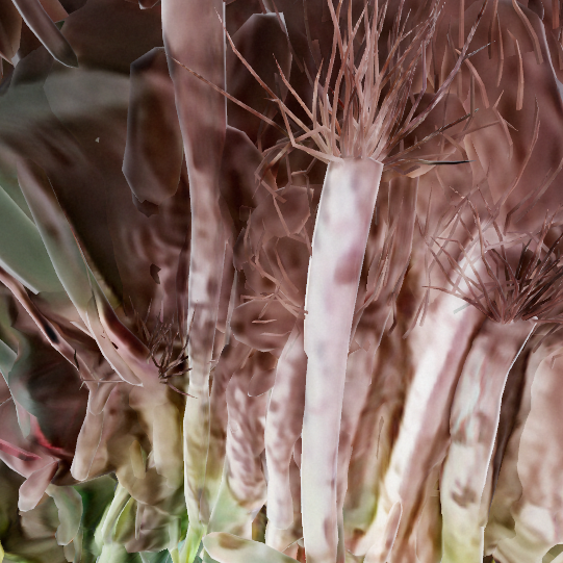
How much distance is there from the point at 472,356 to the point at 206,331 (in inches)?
5.05

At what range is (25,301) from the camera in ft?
0.56

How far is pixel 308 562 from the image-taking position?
0.18 meters

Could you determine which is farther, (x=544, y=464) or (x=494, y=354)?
(x=544, y=464)

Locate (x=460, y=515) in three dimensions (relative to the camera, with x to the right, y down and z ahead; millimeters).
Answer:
(97, 127, 166)

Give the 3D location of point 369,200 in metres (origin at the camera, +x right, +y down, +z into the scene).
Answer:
(0.031, -0.027, 0.118)

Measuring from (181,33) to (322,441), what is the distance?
16.6cm

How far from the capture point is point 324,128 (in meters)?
0.11

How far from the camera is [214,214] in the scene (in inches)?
6.01

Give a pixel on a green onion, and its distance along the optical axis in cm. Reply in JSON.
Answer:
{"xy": [329, 276], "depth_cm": 12.4}

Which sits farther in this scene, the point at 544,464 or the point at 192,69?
the point at 544,464

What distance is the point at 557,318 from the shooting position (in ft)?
0.41

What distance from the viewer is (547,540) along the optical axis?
0.17 meters

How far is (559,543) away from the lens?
6.75 inches

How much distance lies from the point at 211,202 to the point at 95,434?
144 mm

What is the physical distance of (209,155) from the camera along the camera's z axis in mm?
143

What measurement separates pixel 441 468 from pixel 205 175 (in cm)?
19.0

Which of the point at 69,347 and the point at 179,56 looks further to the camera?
the point at 69,347
